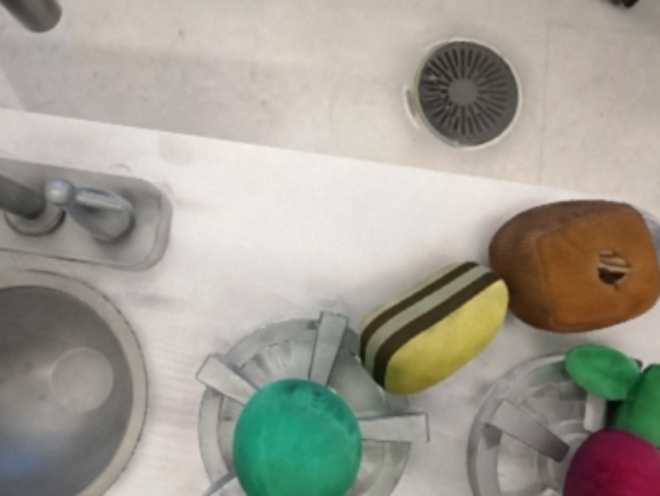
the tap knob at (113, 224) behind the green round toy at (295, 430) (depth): 5.4 centimeters
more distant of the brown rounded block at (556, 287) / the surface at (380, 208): The surface at (380, 208)
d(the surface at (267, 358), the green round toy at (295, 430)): 7.8 centimeters
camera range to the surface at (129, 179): 21.5 centimeters
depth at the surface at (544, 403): 21.7 centimeters
